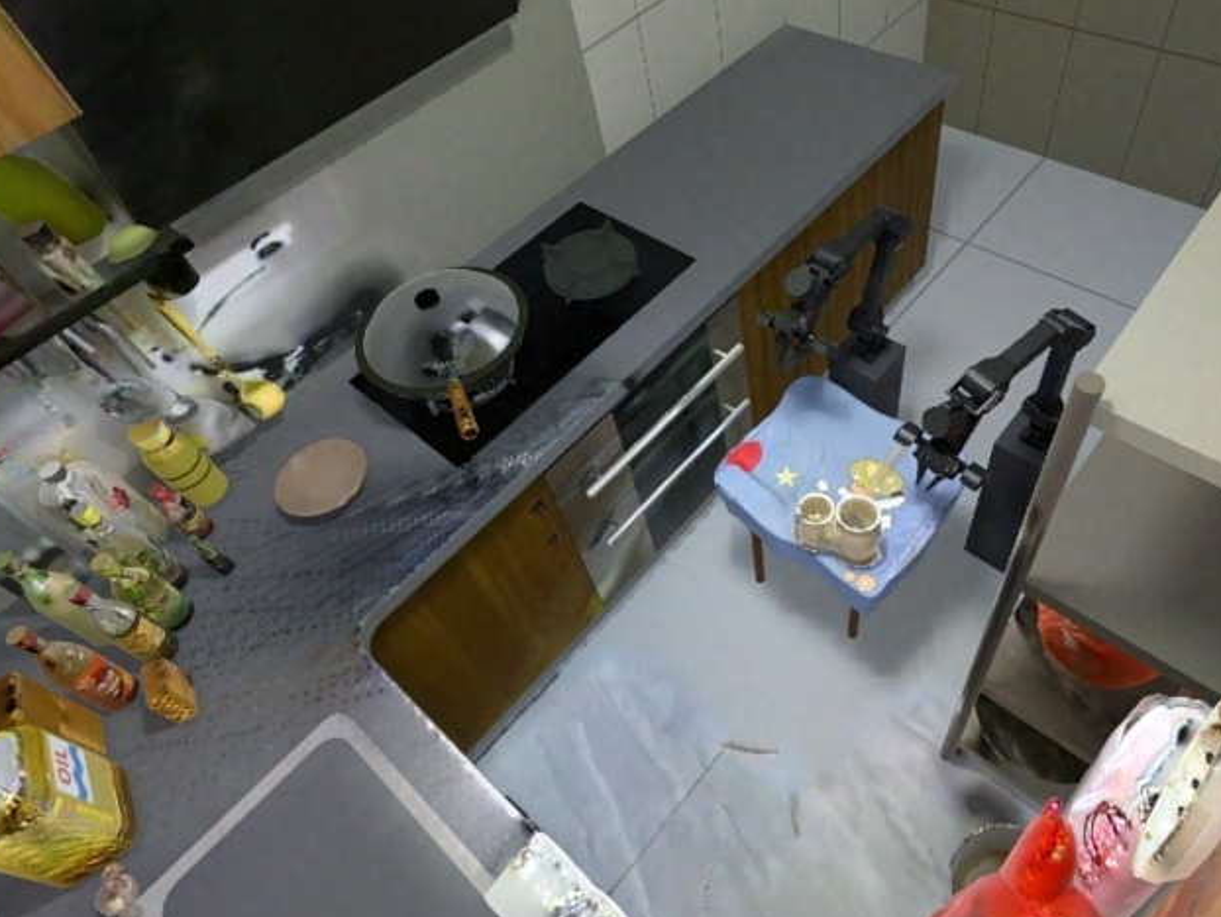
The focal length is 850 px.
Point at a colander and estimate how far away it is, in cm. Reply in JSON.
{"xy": [1220, 772], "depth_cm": 73.3}
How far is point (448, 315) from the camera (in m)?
1.66
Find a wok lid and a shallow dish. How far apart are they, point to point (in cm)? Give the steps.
Wok lid: at (442, 319), depth ~ 165.9 cm
Shallow dish: at (320, 485), depth ~ 169.9 cm
Gap in the image plane ~ 41.9 cm
Depth gap = 169.9 - 165.9 = 4.0 cm
Total distance = sqrt(gap in the image plane**2 + depth gap**2) = sqrt(41.9**2 + 4.0**2) = 42.1 cm
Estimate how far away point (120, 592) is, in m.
1.43
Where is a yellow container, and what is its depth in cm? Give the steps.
Position in the image: (207, 489)
Opposite edges: (139, 424), (215, 500)
Apparent size = sqrt((215 - 139)**2 + (500 - 424)**2) = 107 px
Physical size ~ 21.2 cm
Depth = focal length * physical size / apparent size = 850 * 21.2 / 107 = 168.4 cm
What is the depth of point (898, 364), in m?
2.18
